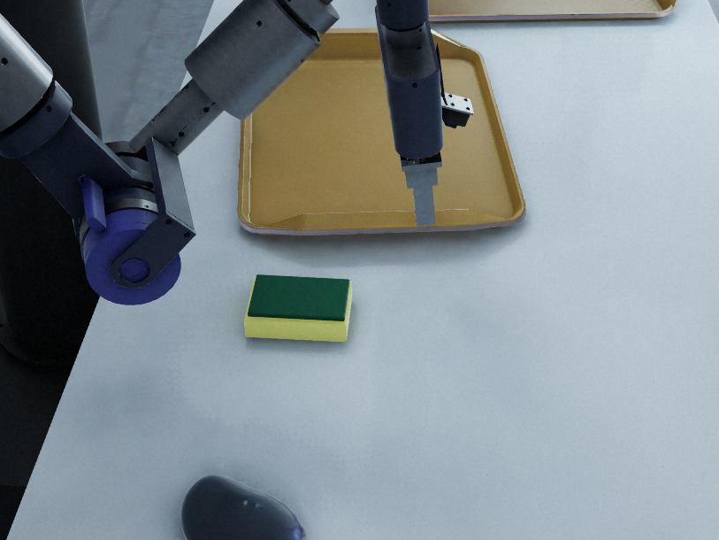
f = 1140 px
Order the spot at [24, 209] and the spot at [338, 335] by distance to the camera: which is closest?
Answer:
the spot at [338, 335]
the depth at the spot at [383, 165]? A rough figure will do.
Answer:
1.3 m
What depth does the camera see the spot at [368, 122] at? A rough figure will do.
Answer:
1.4 m
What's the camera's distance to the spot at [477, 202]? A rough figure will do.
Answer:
1.3 m
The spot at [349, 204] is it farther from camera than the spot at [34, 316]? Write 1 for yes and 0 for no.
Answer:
0
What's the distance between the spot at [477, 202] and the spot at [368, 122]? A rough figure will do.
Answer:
0.2 m
